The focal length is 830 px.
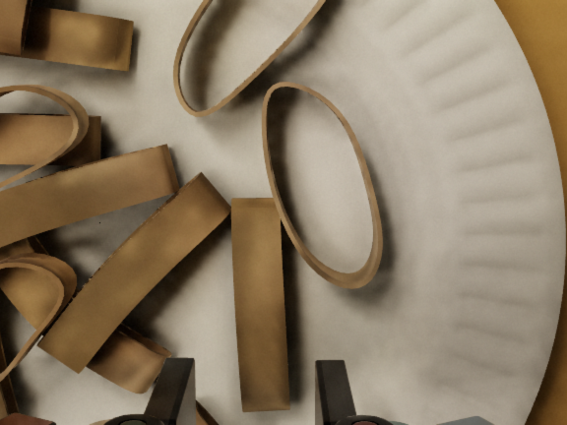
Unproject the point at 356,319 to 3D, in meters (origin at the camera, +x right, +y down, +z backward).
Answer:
(0.020, 0.029, -0.229)

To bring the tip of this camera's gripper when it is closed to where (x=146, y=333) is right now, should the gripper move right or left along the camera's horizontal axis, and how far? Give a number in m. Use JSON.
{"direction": "left", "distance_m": 0.031}

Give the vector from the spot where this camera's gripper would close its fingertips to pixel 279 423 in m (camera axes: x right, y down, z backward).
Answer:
(0.006, 0.015, -0.038)

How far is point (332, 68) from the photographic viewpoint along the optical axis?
0.22 meters

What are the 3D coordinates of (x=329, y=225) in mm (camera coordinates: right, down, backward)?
(12, 4, -225)

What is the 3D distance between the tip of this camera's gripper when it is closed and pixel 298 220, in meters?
0.05

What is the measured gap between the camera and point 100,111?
8.65 inches

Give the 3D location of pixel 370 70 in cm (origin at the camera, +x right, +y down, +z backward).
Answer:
(2.2, -3.6, -21.2)

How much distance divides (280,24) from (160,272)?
0.232 ft

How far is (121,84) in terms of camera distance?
219mm

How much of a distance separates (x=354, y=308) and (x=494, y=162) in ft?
0.18

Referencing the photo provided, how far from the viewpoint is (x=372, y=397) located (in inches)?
9.00

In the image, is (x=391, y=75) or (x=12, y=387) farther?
(x=12, y=387)

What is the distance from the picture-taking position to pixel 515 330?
21.4 cm

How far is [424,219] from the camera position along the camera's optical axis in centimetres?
21.9

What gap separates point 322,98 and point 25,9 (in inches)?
2.91

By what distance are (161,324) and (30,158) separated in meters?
0.06

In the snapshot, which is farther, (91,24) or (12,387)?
(12,387)

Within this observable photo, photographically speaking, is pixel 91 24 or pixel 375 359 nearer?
pixel 91 24

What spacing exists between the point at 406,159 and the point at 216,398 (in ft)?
0.28

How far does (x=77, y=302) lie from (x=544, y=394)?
0.428 feet

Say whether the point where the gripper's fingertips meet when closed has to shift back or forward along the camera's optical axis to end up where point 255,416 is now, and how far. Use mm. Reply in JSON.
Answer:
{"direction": "forward", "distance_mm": 38}

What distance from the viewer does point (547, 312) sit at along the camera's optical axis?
212 millimetres

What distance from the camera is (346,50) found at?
21.3 centimetres

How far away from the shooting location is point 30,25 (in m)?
0.21
